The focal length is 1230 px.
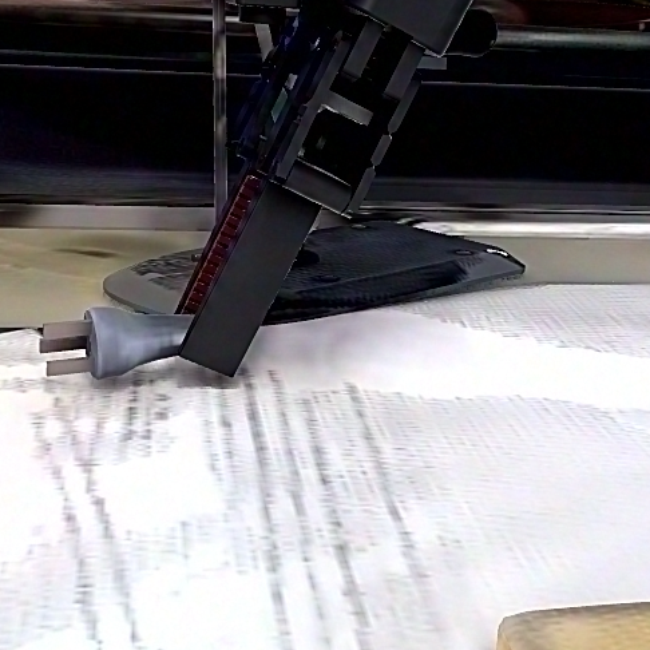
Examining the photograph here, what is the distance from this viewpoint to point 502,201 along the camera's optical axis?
2.879 ft

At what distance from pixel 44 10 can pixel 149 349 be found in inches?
33.36

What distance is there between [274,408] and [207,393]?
0.029 m

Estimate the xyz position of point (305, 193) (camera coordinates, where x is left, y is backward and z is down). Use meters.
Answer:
(0.007, -0.429, -0.046)

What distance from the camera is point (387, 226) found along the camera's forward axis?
0.732 meters

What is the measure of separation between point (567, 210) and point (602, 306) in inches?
8.88

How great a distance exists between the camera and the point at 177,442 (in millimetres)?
419

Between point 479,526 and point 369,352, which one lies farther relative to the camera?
point 369,352

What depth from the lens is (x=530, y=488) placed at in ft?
1.277

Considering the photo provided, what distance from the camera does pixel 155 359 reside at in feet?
1.532

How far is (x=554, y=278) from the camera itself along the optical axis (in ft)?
2.202

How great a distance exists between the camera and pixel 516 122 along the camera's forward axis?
103.0 centimetres

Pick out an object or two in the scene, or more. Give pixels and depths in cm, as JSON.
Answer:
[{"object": "grey power plug", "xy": [155, 335], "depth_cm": 46.2}]

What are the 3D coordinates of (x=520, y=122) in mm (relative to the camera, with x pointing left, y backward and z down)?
(-165, -1030, -171)

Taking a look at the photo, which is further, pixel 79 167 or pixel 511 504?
pixel 79 167

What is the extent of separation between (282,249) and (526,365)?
122mm

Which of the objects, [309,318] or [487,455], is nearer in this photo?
[487,455]

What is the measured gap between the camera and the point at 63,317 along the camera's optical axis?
1.864 feet
